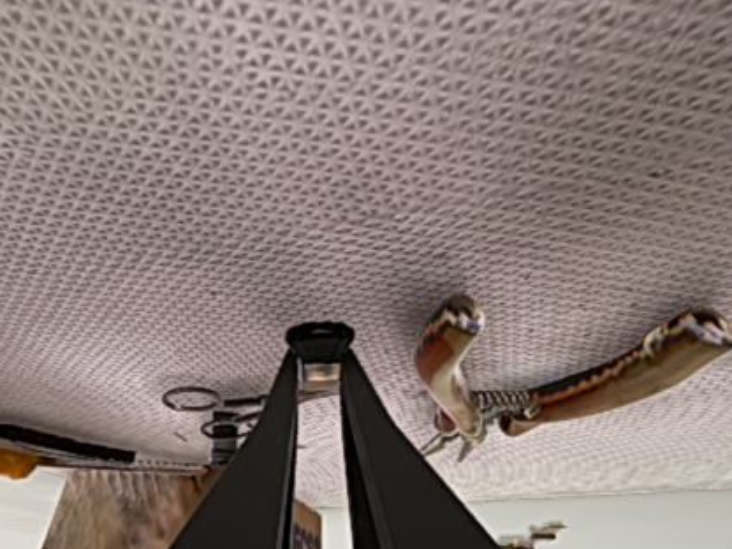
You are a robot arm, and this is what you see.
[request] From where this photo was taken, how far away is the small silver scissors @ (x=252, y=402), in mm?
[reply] 158 mm.
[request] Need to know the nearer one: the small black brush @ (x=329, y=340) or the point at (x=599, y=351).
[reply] The small black brush @ (x=329, y=340).
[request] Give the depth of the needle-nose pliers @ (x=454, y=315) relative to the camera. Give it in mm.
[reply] 109 mm.
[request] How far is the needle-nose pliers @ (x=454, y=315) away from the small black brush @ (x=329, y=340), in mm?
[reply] 34 mm.
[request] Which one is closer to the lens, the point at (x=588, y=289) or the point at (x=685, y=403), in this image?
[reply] The point at (x=588, y=289).
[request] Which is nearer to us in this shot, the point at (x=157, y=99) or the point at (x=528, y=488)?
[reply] The point at (x=157, y=99).
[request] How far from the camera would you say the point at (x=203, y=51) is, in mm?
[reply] 62 mm.
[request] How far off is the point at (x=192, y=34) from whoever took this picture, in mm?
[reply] 60 mm.
